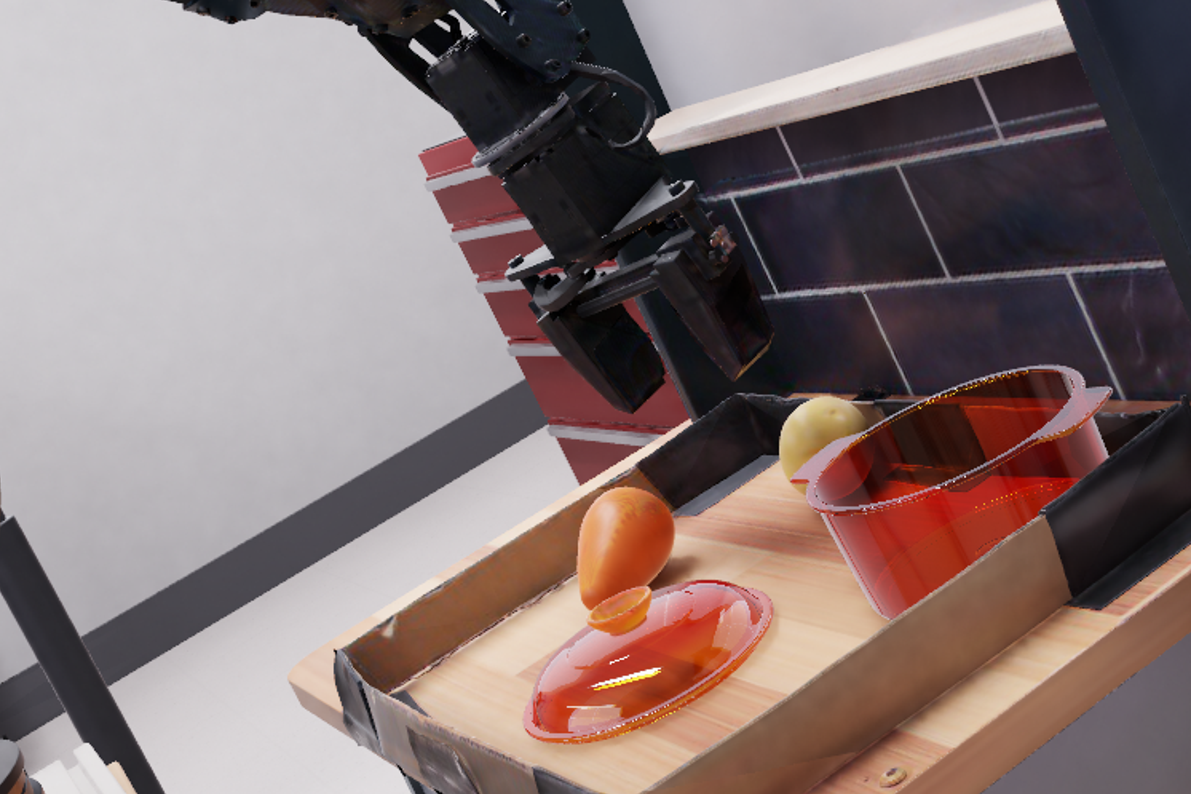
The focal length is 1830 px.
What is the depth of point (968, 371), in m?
0.67
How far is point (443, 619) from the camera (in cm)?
68.2
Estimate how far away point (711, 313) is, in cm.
59.7
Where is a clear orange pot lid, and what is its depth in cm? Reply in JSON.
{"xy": [593, 687], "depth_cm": 54.0}
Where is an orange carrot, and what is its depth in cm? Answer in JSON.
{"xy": [633, 532], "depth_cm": 63.6}
